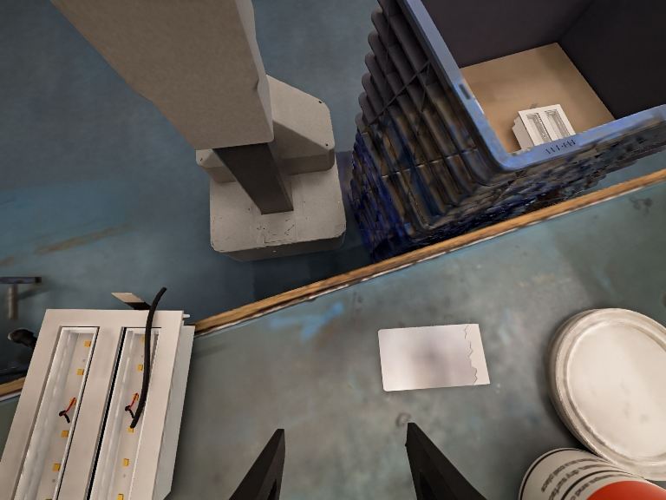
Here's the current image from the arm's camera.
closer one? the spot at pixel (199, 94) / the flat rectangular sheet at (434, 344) flat rectangular sheet at (434, 344)
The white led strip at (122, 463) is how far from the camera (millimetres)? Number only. 154
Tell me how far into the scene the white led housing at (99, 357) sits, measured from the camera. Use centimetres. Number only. 16.2
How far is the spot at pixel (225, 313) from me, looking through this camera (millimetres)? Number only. 207
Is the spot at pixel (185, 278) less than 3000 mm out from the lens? Yes
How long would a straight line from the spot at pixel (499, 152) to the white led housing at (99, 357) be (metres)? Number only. 0.437
